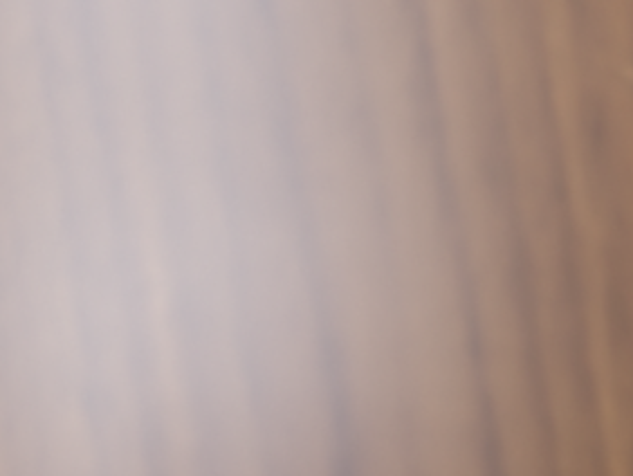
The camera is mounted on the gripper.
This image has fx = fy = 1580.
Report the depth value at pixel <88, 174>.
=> It's roughly 154 mm from the lens.
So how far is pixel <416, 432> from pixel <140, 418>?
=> It comes to 26 mm.
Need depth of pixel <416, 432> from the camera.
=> I'd estimate 146 mm.
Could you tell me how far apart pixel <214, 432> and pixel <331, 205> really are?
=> Estimated: 24 mm.
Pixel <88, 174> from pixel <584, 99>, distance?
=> 48 mm
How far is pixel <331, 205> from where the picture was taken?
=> 151 mm.
